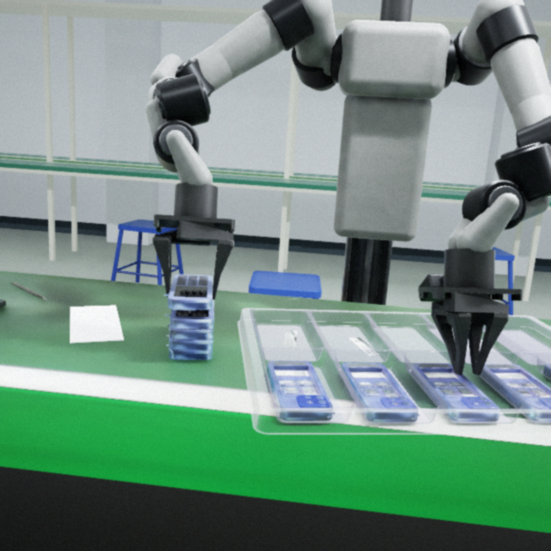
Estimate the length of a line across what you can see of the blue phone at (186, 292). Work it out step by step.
Real size ≈ 5.5 cm
Endpoints: (168, 292), (212, 292)
Size in pixels = 212 − 168 = 44 px
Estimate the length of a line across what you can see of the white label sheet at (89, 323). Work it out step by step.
Real size ≈ 7.0 cm
Endpoints: (69, 324), (120, 322)
Size in pixels = √((120 − 69)² + (324 − 322)²) = 51 px
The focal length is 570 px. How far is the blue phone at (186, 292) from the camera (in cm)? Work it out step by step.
Distance = focal length × real size ÷ size in pixels = 570 × 5.5 ÷ 44 = 71.2 cm
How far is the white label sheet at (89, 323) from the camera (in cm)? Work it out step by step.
Distance = focal length × real size ÷ size in pixels = 570 × 7.0 ÷ 51 = 78.2 cm
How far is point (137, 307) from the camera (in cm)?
91.9
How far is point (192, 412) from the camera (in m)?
0.586
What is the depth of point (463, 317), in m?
0.641
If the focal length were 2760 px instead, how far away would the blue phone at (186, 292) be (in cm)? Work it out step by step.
Distance = focal length × real size ÷ size in pixels = 2760 × 5.5 ÷ 44 = 345.0 cm
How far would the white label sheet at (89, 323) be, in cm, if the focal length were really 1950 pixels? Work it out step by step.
Distance = focal length × real size ÷ size in pixels = 1950 × 7.0 ÷ 51 = 267.6 cm
